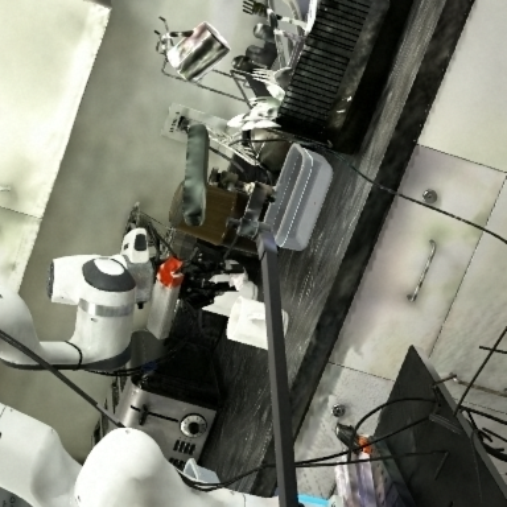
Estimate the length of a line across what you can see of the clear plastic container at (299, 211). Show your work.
True size ≈ 17.9 cm
Edges: (280, 246), (315, 152)
Size in the image = √((315 - 280)² + (246 - 152)²) = 100 px
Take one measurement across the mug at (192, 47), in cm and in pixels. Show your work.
True size ≈ 9.5 cm
Edges: (173, 67), (212, 27)
Size in the image = √((212 - 173)² + (67 - 27)²) = 56 px
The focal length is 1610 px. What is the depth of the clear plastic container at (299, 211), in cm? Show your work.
Distance from the camera = focal length × true size / size in the image = 1610 × 17.9 / 100 = 288.2 cm
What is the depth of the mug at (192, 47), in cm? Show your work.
Distance from the camera = focal length × true size / size in the image = 1610 × 9.5 / 56 = 273.1 cm
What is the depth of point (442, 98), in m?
2.552
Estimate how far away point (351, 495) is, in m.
2.405
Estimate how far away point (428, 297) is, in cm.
267.2
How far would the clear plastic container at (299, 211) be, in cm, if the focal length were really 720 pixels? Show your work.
Distance from the camera = focal length × true size / size in the image = 720 × 17.9 / 100 = 128.9 cm
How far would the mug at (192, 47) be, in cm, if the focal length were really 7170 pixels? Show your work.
Distance from the camera = focal length × true size / size in the image = 7170 × 9.5 / 56 = 1216.3 cm
